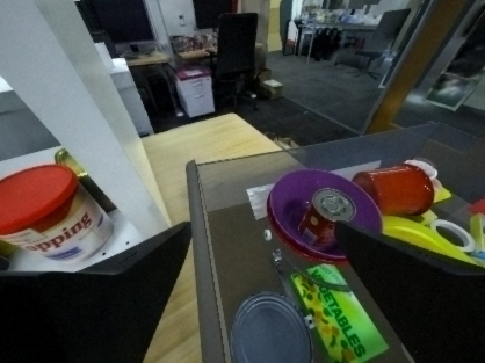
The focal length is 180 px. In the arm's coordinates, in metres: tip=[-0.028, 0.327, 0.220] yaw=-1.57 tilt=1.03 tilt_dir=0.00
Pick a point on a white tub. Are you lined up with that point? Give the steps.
White tub: at (75, 232)
Going straight down, the gripper lands at: (251, 297)
Gap right in the picture ≈ -0.216 m
Gap up in the picture ≈ 0.049 m
Picture right, in the arm's axes = (cos(yaw), sin(yaw)) = (cos(-1.57), sin(-1.57)) = (0.001, -1.000)
Picture up, in the arm's axes = (-sin(yaw), cos(yaw)) = (1.000, 0.001)
Move = gap right * picture right + gap up * picture up = -0.216 * (0.001, -1.000) + 0.049 * (1.000, 0.001) = (0.049, 0.216) m
Target = tip + move = (-0.028, 0.327) + (0.049, 0.216) = (0.021, 0.543) m
Length of the move = sqrt(0.049^2 + 0.216^2) = 0.221 m
Lined up (within 0.02 m)? 0.221 >= 0.02, so no
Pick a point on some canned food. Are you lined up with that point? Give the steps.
Canned food: at (319, 218)
Going straight down, the gripper lands at: (251, 297)
Gap right in the picture ≈ 0.092 m
Gap up in the picture ≈ 0.075 m
Picture right, in the arm's axes = (cos(yaw), sin(yaw)) = (cos(-1.57), sin(-1.57)) = (0.001, -1.000)
Picture up, in the arm's axes = (-sin(yaw), cos(yaw)) = (1.000, 0.001)
Move = gap right * picture right + gap up * picture up = 0.092 * (0.001, -1.000) + 0.075 * (1.000, 0.001) = (0.075, -0.092) m
Target = tip + move = (-0.028, 0.327) + (0.075, -0.092) = (0.047, 0.235) m
Length of the move = sqrt(0.075^2 + (-0.092)^2) = 0.119 m
Lined up (within 0.02 m)? 0.119 >= 0.02, so no
